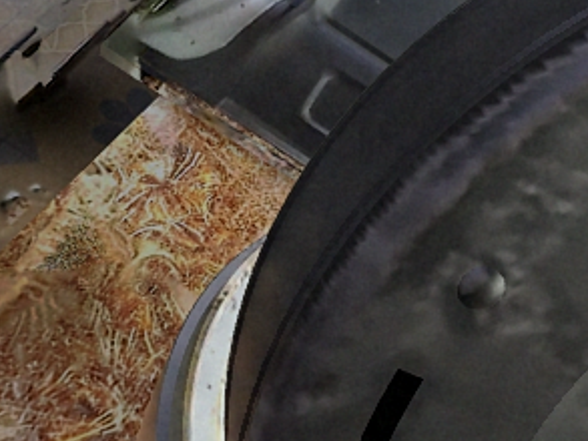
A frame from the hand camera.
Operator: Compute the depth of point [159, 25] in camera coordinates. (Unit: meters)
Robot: 0.490 meters
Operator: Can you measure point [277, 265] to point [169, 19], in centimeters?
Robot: 41.6 centimeters
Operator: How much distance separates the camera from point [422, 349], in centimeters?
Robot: 8.0 centimeters
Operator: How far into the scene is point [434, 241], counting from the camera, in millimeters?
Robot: 76 millimeters
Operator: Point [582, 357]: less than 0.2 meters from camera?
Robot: Yep
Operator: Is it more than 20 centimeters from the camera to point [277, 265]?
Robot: Nope
